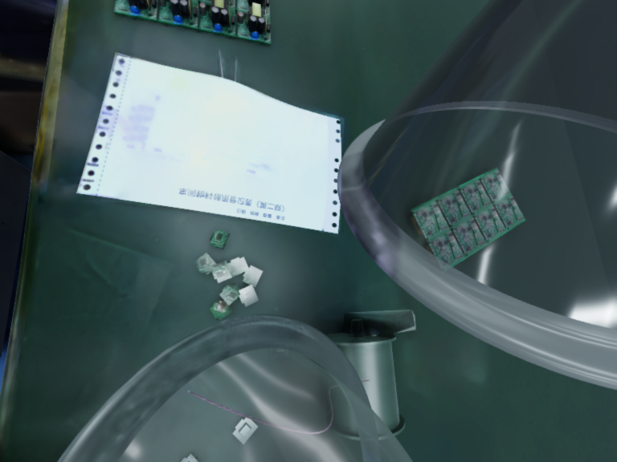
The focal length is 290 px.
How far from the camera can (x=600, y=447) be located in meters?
0.342

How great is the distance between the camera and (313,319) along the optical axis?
275 mm

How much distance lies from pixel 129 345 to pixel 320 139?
262 mm

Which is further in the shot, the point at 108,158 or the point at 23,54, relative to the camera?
the point at 23,54

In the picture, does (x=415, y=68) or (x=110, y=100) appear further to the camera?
(x=415, y=68)

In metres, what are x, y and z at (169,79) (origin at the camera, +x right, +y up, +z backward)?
(-0.136, 0.149, -0.282)

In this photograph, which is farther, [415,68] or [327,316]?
[415,68]

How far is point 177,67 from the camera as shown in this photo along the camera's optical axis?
0.290m

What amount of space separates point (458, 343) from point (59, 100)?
0.455 meters

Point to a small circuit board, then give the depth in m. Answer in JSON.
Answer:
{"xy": [218, 272], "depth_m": 0.256}

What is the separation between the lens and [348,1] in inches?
15.02

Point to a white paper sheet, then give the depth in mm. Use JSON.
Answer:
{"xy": [221, 143], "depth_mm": 282}

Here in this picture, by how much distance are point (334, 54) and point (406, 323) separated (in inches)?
12.64

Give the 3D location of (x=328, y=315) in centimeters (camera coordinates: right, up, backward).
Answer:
(2.0, -8.2, -28.0)

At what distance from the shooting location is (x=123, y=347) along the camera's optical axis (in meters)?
0.225

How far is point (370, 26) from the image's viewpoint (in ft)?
1.257

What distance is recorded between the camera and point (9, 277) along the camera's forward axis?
71.9 centimetres

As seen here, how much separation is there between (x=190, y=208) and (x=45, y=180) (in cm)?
11.2

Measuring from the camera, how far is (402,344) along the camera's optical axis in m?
0.296
